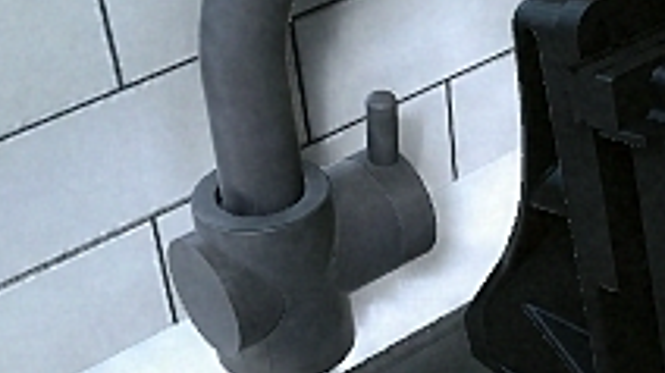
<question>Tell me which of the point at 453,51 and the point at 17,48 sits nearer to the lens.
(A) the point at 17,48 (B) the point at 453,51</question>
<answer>A</answer>
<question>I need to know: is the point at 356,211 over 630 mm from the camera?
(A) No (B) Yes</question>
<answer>A</answer>
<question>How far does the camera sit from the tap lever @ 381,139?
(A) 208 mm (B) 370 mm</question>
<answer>B</answer>
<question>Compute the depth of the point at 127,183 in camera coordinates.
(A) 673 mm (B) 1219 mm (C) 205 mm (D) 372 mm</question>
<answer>D</answer>
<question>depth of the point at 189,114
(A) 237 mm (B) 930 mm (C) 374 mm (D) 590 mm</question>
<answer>C</answer>
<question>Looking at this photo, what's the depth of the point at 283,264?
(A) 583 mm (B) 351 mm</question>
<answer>B</answer>
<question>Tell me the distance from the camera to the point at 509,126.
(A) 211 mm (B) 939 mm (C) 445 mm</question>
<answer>C</answer>
